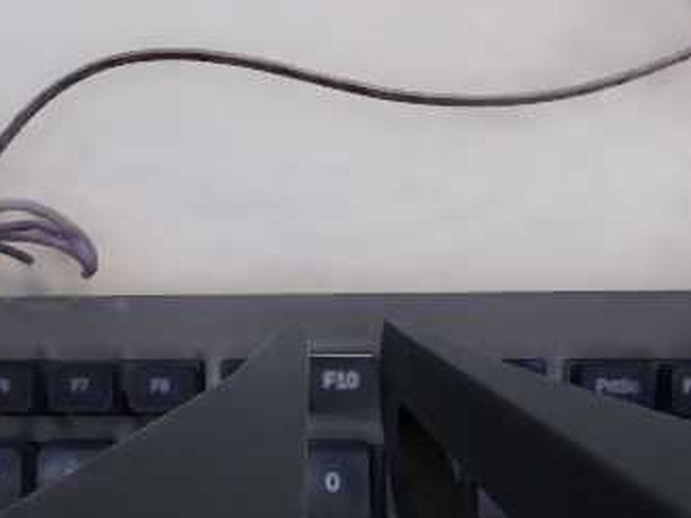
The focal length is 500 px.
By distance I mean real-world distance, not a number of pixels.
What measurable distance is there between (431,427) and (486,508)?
2.44 inches

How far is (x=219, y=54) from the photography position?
0.354 feet

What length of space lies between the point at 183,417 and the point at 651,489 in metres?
0.028

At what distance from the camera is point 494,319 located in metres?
0.116

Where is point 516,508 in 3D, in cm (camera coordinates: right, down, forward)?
(1.3, 2.0, 4.0)

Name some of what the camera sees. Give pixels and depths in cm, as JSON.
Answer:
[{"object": "thin cable", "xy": [77, 240], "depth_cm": 10.3}, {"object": "pause key", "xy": [685, 395], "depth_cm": 11.3}]

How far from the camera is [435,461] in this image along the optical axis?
70mm

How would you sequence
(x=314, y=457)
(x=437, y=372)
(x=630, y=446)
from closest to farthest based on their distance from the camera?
(x=630, y=446) < (x=437, y=372) < (x=314, y=457)

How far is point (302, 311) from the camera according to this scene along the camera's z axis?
0.369ft

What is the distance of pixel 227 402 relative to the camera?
0.126 ft

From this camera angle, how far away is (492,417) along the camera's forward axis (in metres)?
0.044

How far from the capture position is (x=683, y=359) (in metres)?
0.120

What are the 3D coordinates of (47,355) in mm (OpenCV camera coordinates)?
(-69, 22, 107)

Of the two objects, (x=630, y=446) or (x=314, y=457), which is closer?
(x=630, y=446)

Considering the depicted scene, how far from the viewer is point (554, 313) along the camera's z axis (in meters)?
0.117

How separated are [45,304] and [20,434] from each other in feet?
0.099
